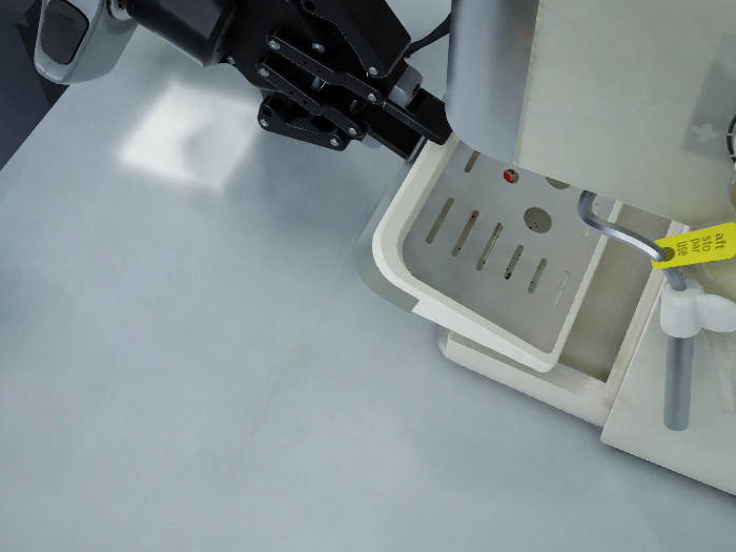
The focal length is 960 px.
Input: How far apart are the silver perforated steel grate near [426, 259] and the drip tray near [386, 274] in real space, point to point?
Output: 0.9 inches
Input: How far does pixel [274, 295] sit from pixel [432, 514]?
A) 2.9 inches
B) 1.4 inches
C) 0.7 inches
D) 6.1 inches
Output: D
Input: Are the camera and the silver perforated steel grate near [426, 259] separated by more than 10 inches?
A) Yes
B) No
Output: A
